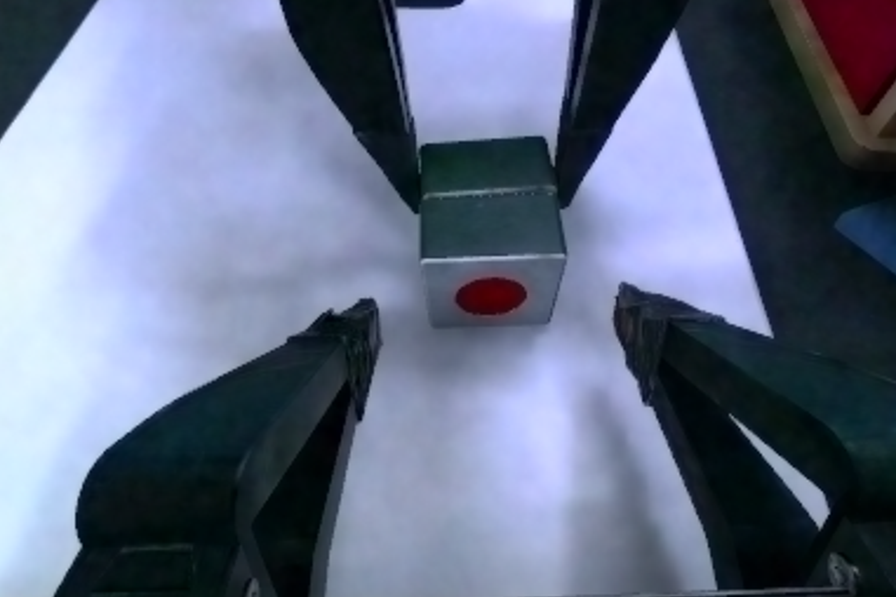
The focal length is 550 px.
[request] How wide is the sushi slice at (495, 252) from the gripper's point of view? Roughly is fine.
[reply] ~4 centimetres
